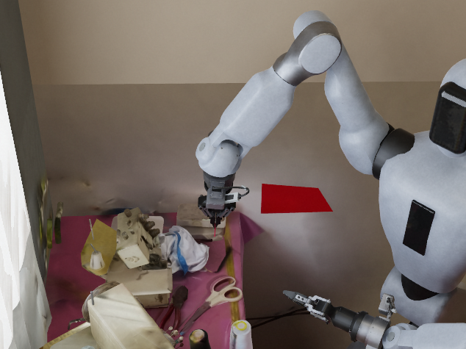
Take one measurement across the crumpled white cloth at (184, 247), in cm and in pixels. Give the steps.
Actual size ≈ 12.1 cm
Edge pixels: (181, 227), (188, 271)
Size in pixels = √((188 − 181)² + (271 − 227)²) = 45 px
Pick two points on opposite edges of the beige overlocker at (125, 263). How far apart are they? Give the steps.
Actual size ≈ 18.6 cm
Edge pixels: (92, 273), (161, 254)
Size in pixels = √((161 − 92)² + (273 − 254)²) = 72 px
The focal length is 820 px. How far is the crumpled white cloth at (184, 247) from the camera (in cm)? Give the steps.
Depth = focal length × actual size / size in pixels = 820 × 12.1 / 45 = 220.5 cm
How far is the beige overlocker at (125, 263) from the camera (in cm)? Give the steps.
Depth = focal length × actual size / size in pixels = 820 × 18.6 / 72 = 211.8 cm
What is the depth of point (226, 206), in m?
2.018
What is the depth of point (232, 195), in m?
1.886
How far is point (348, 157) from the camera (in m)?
1.965
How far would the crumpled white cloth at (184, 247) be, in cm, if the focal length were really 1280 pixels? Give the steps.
Depth = focal length × actual size / size in pixels = 1280 × 12.1 / 45 = 344.2 cm
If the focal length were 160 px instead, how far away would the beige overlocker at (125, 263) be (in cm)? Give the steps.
Depth = focal length × actual size / size in pixels = 160 × 18.6 / 72 = 41.3 cm
